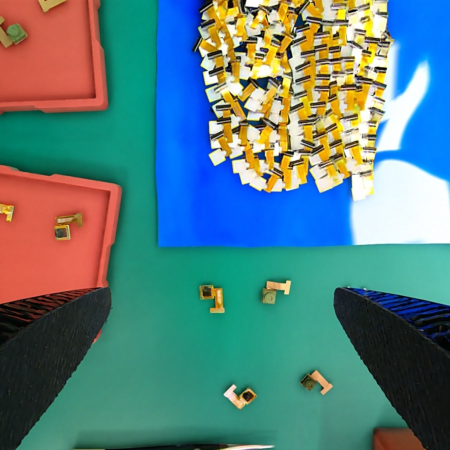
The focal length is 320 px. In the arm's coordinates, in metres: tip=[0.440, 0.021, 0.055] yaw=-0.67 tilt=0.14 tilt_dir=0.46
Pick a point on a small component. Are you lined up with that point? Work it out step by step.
Small component: pixel (14, 35)
Spot straight below the gripper: (218, 263)
Offset right in the image ≈ -0.116 m
Offset up in the image ≈ 0.134 m
Image right, in the arm's axes = (cos(yaw), sin(yaw)) = (cos(-0.67), sin(-0.67)) = (0.784, -0.621)
Image up, in the arm's axes = (-sin(yaw), cos(yaw)) = (0.621, 0.784)
Move = offset right × image right + offset up × image up = -0.116 × (0.784, -0.621) + 0.134 × (0.621, 0.784) = (-0.008, 0.177) m
New position = tip + move = (0.440, 0.021) + (-0.008, 0.177) = (0.432, 0.198) m
Length of the move = √((-0.008)² + 0.177²) = 0.177 m
Lined up (within 0.02 m)? 0.177 ≥ 0.02, so no
